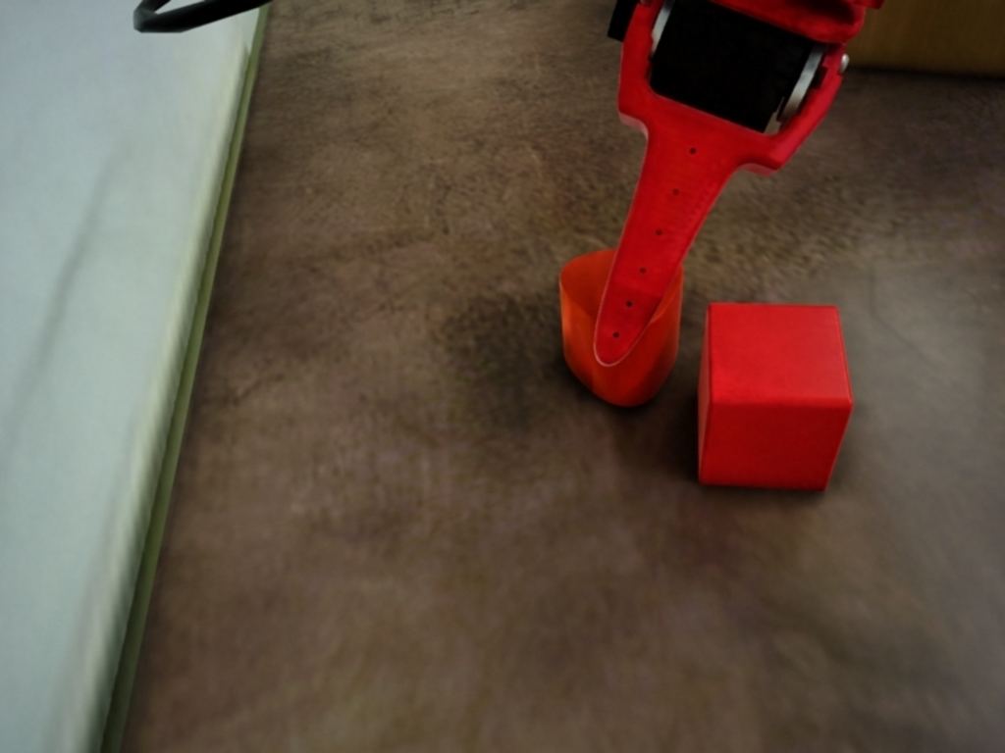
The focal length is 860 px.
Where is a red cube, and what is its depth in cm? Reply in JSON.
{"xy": [798, 410], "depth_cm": 22.1}
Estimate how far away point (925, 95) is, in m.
0.374
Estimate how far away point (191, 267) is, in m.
0.377
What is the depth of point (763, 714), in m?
0.206
